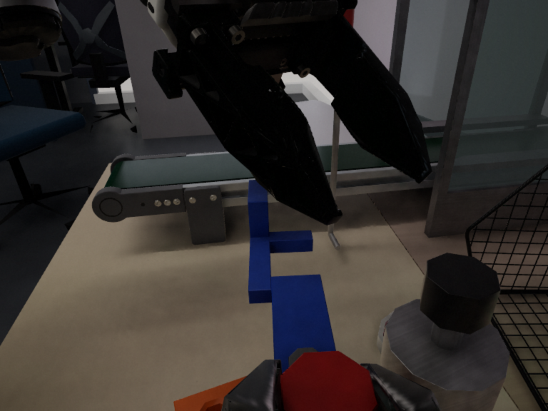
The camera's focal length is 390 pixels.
Could you tell me how far apart the green conveyor at (136,190) and the surface at (437,192) really are?

~33.3cm.

camera to the surface at (298,161) longer than camera to the green conveyor at (136,190)? (Y/N)

N.

Guess how far the surface at (370,103) is from the lens.

~15.0cm.

